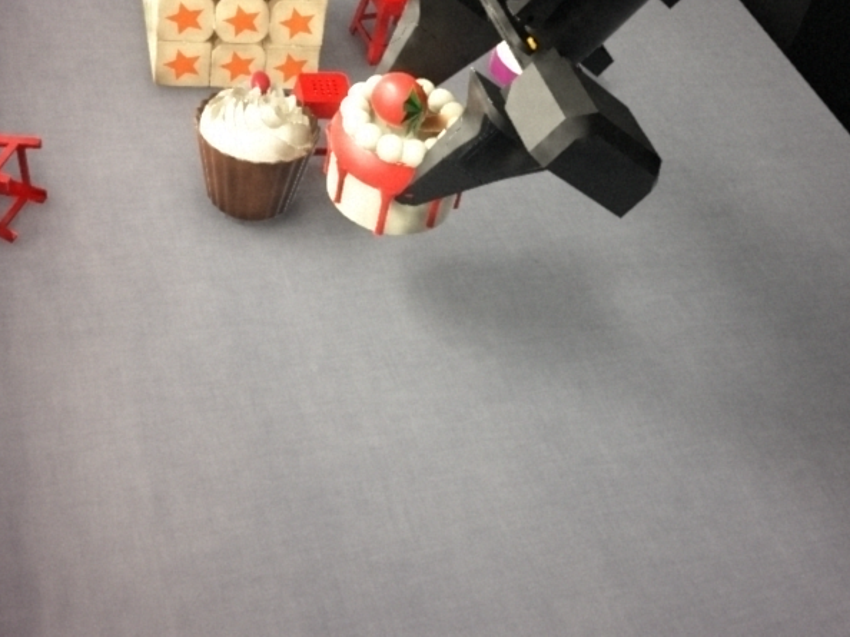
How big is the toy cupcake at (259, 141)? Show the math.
Actual span ≈ 6.7 cm
Edge pixels: (249, 80), (273, 217)
Span in the image = √((273 - 249)² + (217 - 80)²) = 139 px
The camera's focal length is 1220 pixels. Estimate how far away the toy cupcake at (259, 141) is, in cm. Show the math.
Distance = focal length · actual span / span in the image = 1220 · 6.7 / 139 = 58.8 cm
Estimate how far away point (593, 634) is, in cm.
47.9
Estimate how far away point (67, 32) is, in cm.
66.9
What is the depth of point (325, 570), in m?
0.471
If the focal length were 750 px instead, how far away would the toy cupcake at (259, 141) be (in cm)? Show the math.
Distance = focal length · actual span / span in the image = 750 · 6.7 / 139 = 36.2 cm
